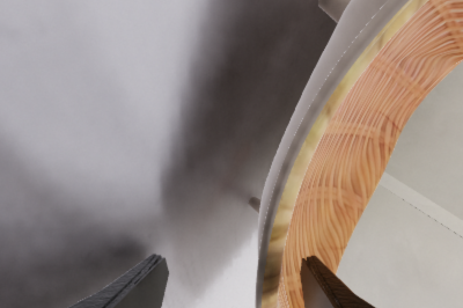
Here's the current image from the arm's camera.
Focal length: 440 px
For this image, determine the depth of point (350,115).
about 234 millimeters
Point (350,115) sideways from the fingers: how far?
58 millimeters to the right
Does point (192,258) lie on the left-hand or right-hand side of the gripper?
left
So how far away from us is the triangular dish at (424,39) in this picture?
about 234 millimeters
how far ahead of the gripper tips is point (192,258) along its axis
about 28 millimeters
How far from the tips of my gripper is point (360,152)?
about 144 millimeters
